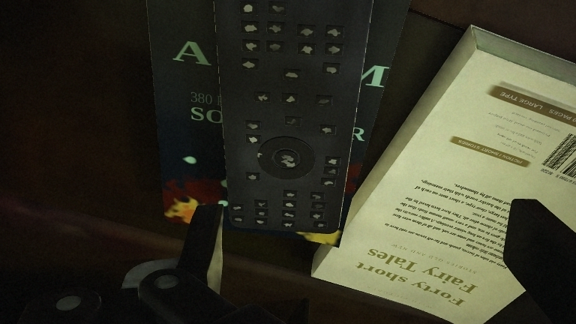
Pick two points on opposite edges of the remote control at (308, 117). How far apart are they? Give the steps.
True size ≈ 5.7 cm
Opposite edges: (222, 117), (355, 117)
Size in the image = 355 - 222 = 133 px
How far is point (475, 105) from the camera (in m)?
0.255
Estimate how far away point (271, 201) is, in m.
0.266
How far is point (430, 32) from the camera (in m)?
0.256
